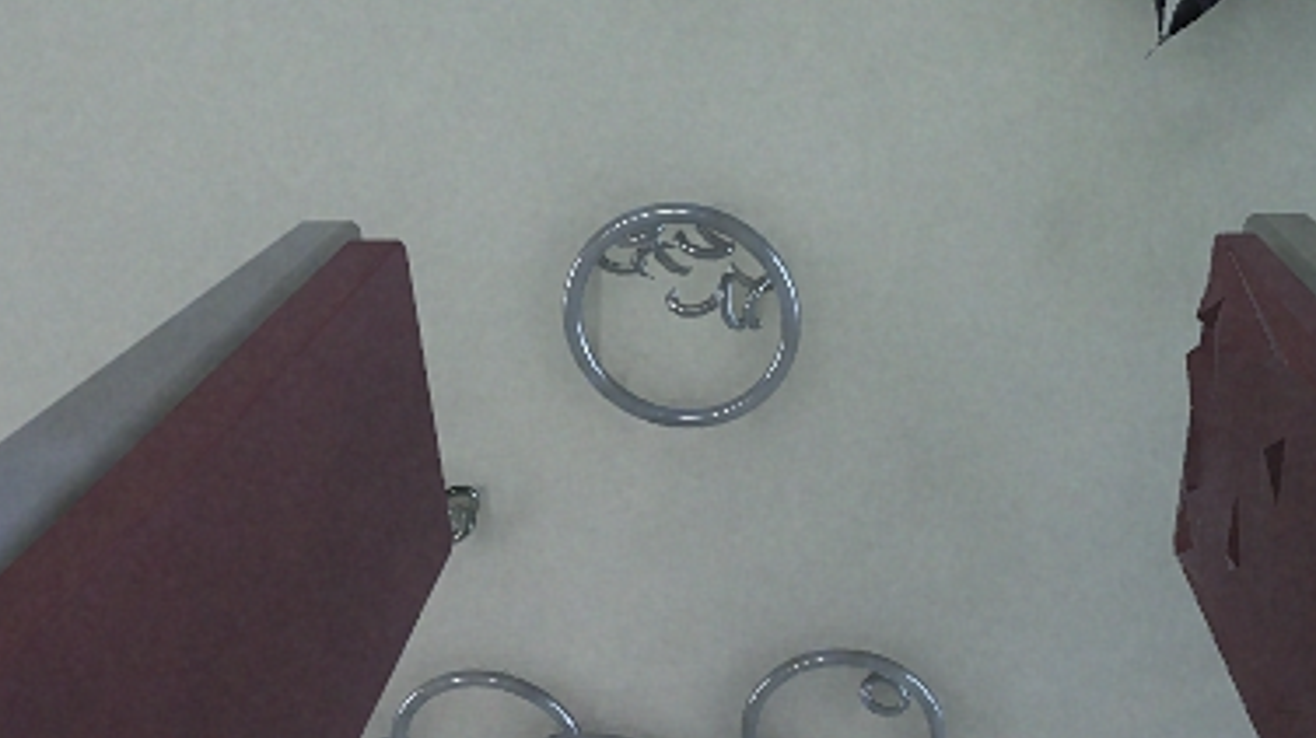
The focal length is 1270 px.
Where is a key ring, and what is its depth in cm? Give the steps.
Position in the image: (782, 362)
Edge pixels: (564, 316), (801, 316)
Apparent size = 801 - 564 = 237 px
Actual size: about 2.6 cm
Depth = focal length * actual size / apparent size = 1270 * 2.6 / 237 = 13.9 cm
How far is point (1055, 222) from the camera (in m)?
0.13
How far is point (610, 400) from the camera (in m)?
0.14
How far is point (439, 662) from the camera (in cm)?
16.2
